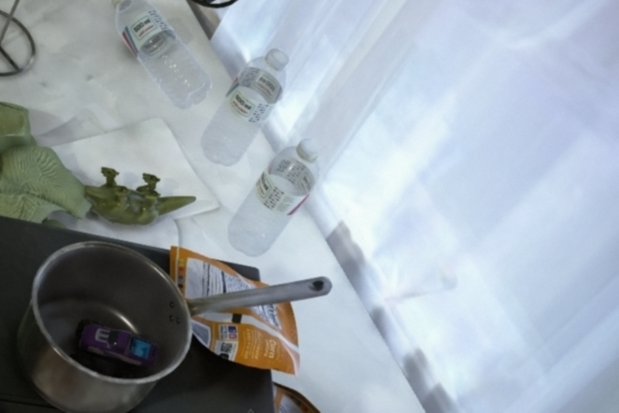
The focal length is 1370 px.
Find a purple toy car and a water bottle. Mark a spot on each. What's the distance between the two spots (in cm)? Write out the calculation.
Purple toy car: pixel (110, 348), depth ≈ 126.4 cm
Water bottle: pixel (260, 94), depth ≈ 174.8 cm
Gap in the image plane ≈ 28.6 cm
Depth gap = 174.8 − 126.4 = 48.4 cm
Distance = √(gap in the image plane² + depth gap²) = √(28.6² + 48.4²) = 56.2 cm
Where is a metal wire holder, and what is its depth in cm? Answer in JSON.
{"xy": [18, 71], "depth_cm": 179.5}
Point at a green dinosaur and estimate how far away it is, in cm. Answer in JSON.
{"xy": [126, 204], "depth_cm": 166.7}
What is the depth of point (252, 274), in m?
1.463
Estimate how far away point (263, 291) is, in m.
1.321
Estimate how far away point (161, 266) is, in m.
1.415
